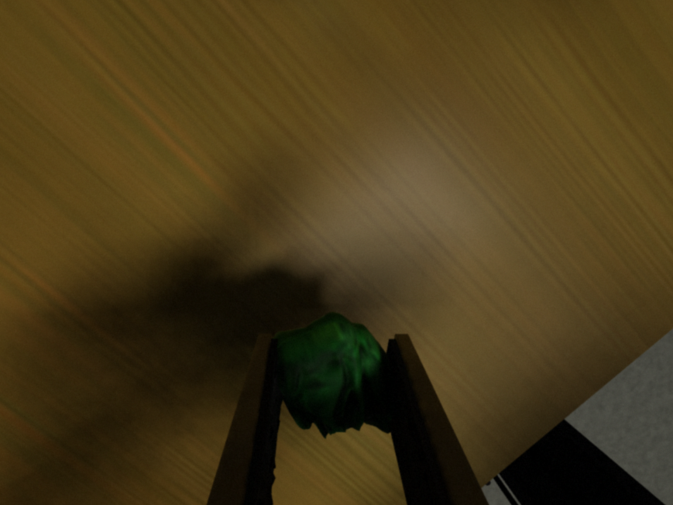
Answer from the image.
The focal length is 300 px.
Question: Please report the distance between the lens and the green crumpled paper at pixel (321,387). Reply in plain English.
Answer: Estimated at 8.4 cm.

Question: The spot at (269,105) is how far from the camera? Reply in plain English.
Answer: The depth is 13.1 cm.

Question: the spot at (592,100) or the spot at (110,168) nearer to camera
Reply in plain English.
Answer: The spot at (110,168) is closer to the camera.

Question: Work out how far the spot at (65,21) is from the green crumpled paper at pixel (321,387). Reply in plain English.
Answer: 17.7 cm

Question: How far into the scene is the spot at (65,21), counting from the camera? Reply in plain English.
Answer: Estimated at 11.4 cm.

Question: Is the distance from the camera to the spot at (247,444) greater than the distance to the spot at (322,425)? Write 1 for yes and 0 for no.
Answer: 0

Question: For this image, determine the depth of the spot at (617,57). Reply in plain English.
Answer: Somewhere near 14.7 cm.

Question: What is the direct line distance between the spot at (322,425) and the spot at (269,105)? Reply in plain English.
Answer: Approximately 12.8 cm.

